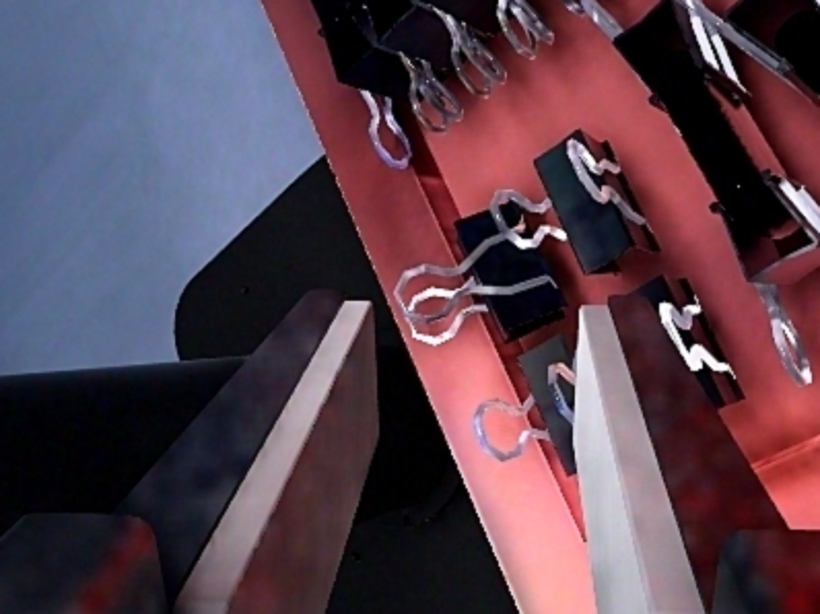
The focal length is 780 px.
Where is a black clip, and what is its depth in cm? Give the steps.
Pixel: (526, 281)
Opposite edges: (406, 321), (542, 253)
Span in the image = sqrt((542 - 406)^2 + (321 - 253)^2) = 152 px
True span ≈ 3.9 cm
Distance from the camera = focal length * true span / span in the image = 780 * 3.9 / 152 = 20.0 cm
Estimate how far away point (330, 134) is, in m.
0.242
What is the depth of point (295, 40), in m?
0.251
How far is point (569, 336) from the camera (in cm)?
19.5
